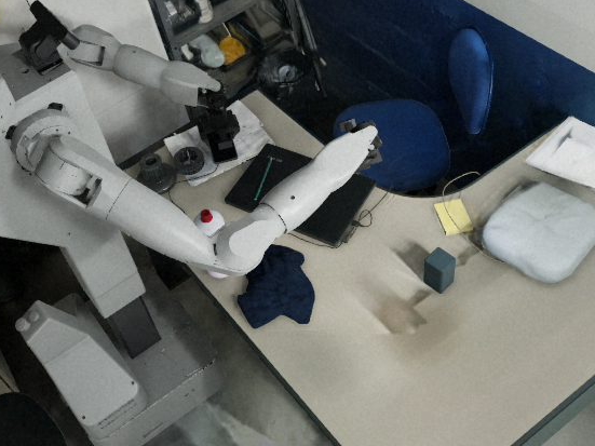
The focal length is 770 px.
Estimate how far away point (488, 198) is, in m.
2.187
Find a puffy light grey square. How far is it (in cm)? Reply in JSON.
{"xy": [552, 238], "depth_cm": 198.2}
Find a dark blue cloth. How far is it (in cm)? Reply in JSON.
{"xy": [269, 301], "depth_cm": 206.4}
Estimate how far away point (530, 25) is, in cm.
229.8
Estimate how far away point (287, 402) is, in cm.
267.7
